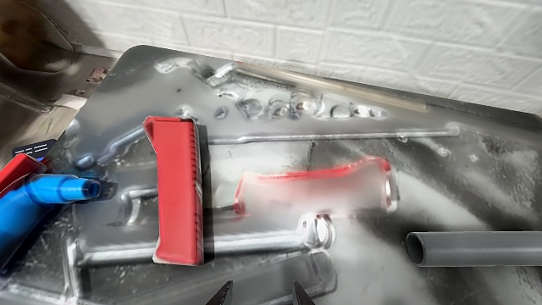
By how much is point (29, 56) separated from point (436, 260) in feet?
2.614

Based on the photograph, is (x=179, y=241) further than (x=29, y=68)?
No

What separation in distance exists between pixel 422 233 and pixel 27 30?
2.512ft

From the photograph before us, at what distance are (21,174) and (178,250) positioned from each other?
133 mm

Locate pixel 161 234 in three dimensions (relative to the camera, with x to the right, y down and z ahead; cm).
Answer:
(-7.2, 5.4, 15.8)

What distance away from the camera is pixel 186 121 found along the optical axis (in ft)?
0.650

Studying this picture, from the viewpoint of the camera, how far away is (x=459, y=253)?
0.500 feet

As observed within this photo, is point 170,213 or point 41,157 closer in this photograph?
point 170,213

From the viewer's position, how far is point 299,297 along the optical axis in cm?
9.3

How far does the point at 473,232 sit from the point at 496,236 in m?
0.012

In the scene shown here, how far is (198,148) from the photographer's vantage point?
8.01 inches

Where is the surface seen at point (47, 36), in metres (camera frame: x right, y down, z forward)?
(-0.496, -0.256, 0.531)

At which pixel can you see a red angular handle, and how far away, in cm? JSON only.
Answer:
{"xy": [173, 207], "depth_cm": 16.5}

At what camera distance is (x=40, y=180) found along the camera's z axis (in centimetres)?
16.9

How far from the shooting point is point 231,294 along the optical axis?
0.107 metres

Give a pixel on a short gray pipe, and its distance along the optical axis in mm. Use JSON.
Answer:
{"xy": [492, 255], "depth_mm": 152}

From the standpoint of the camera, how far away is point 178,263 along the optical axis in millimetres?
151

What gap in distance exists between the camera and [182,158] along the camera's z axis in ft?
0.599
